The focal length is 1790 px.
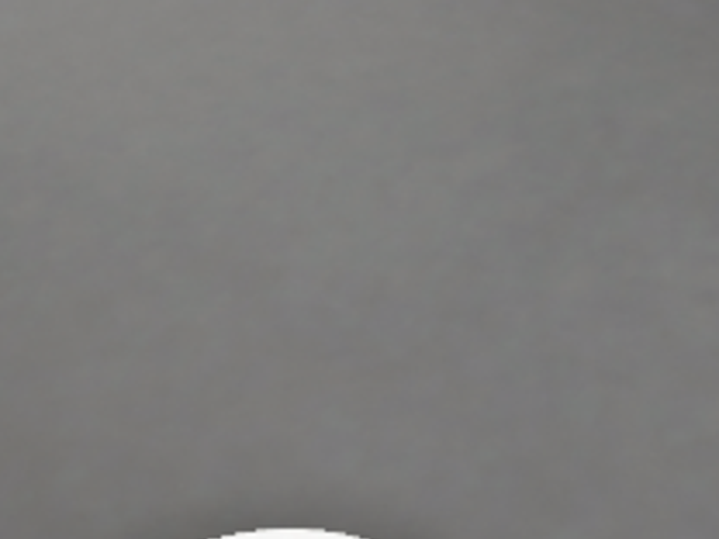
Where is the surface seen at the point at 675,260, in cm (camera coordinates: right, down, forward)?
(5.2, -0.1, 29.1)

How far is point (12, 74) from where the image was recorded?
0.35 metres

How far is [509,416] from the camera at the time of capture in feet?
0.88

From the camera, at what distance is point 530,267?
294 mm

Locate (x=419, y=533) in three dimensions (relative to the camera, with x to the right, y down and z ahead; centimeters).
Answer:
(0.9, 3.7, 25.4)

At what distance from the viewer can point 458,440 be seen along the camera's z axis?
0.874 feet

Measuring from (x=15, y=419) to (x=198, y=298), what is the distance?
0.04 metres

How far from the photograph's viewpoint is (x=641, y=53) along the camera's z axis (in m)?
0.34

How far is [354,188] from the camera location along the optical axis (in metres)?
0.32

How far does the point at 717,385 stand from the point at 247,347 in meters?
0.07

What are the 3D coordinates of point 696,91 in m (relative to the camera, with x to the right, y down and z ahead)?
(0.062, -0.033, 0.326)

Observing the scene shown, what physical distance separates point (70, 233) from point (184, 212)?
20 mm

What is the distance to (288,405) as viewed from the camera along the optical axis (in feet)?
0.91

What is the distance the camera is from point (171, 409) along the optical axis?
0.914 feet

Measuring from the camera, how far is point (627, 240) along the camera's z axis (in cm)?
29.7

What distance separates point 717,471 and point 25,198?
0.446 ft
